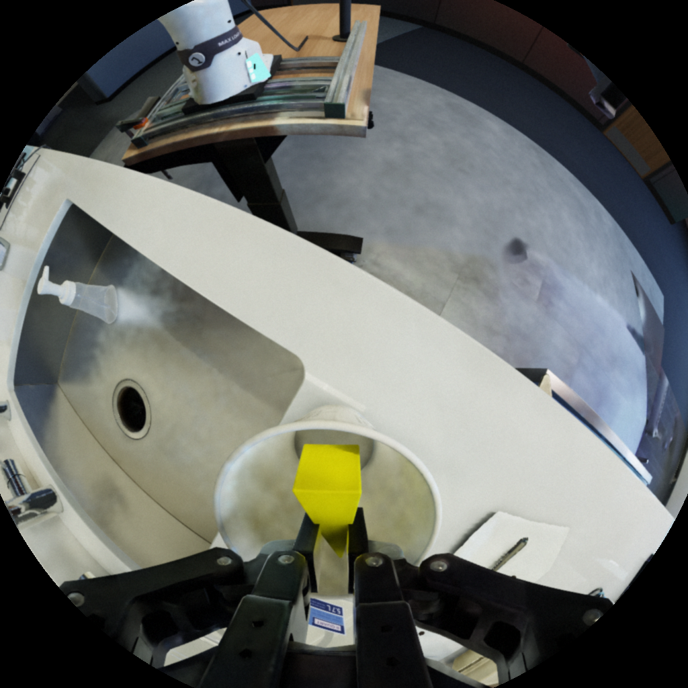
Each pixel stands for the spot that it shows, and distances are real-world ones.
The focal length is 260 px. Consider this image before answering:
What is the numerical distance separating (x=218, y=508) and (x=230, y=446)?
31.6 cm

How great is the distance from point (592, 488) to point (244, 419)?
506 mm

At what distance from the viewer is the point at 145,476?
0.34 metres

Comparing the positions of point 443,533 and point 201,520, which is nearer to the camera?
point 443,533

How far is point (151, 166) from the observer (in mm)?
440

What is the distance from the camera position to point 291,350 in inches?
7.68

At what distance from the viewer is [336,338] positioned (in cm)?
19.6

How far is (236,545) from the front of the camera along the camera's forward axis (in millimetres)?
78

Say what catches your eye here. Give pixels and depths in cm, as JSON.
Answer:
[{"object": "clear soap pump bottle", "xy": [101, 297], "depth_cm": 32.1}]

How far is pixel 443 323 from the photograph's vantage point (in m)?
0.20

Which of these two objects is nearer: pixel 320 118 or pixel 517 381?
pixel 517 381

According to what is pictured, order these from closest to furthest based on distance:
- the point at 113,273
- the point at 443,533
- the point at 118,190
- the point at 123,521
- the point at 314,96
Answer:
the point at 443,533, the point at 118,190, the point at 123,521, the point at 314,96, the point at 113,273

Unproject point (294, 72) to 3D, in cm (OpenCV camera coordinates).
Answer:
(-11.6, -63.8, 35.6)

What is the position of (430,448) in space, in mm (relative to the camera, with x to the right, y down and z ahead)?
(70, 85, 190)

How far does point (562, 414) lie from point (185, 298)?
1.759 ft

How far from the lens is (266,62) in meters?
0.30

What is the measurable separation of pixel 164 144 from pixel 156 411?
569mm

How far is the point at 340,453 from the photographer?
0.10m
